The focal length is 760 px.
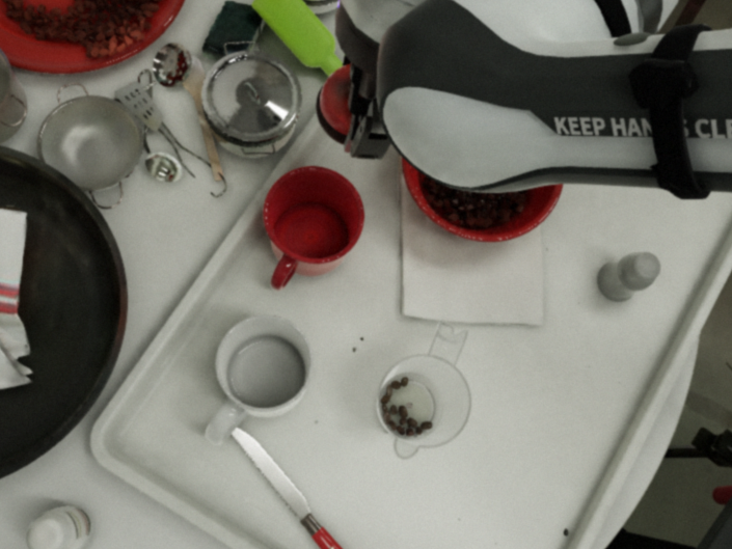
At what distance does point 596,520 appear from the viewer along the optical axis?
704mm

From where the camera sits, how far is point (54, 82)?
778 millimetres

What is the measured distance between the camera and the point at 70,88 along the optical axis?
0.778 metres

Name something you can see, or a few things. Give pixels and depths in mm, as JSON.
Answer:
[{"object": "metal bowl", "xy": [99, 161], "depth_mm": 755}, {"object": "red mug", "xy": [300, 237], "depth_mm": 761}, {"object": "clear jug", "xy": [435, 371], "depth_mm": 702}, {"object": "metal utensil", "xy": [155, 117], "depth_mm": 771}, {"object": "white mug", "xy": [272, 376], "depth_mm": 721}, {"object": "small grey shaker", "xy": [628, 274], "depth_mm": 731}]

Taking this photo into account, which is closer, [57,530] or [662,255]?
[57,530]

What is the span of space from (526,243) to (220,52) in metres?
0.373

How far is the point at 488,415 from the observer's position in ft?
2.433

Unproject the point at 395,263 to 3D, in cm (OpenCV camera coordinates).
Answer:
(3.0, -1.2, 76.8)

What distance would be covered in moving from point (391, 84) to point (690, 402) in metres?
0.864

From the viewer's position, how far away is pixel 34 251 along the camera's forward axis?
0.731 meters

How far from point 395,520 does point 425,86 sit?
19.22 inches

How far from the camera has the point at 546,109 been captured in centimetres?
30.5

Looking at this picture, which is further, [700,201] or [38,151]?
[700,201]

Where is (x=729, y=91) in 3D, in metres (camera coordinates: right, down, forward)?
(0.124, -0.062, 0.256)

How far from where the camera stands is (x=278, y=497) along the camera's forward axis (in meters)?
0.702

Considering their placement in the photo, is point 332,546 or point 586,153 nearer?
point 586,153

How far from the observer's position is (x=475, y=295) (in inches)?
30.10

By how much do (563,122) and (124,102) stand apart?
581 millimetres
